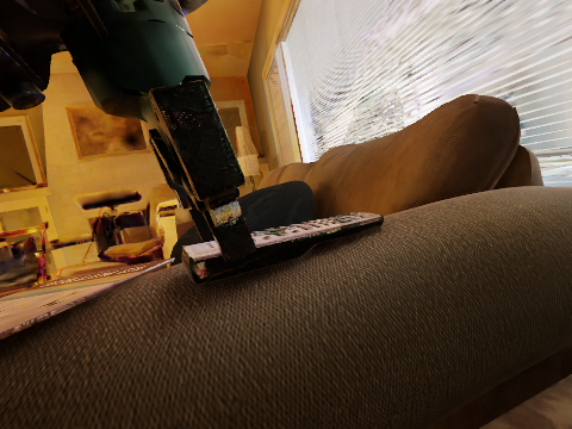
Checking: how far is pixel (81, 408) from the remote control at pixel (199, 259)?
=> 0.10m.
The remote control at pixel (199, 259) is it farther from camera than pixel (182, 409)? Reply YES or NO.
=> YES.
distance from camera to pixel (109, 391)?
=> 0.16m.
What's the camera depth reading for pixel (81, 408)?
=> 0.16m.
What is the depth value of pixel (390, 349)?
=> 0.18m.
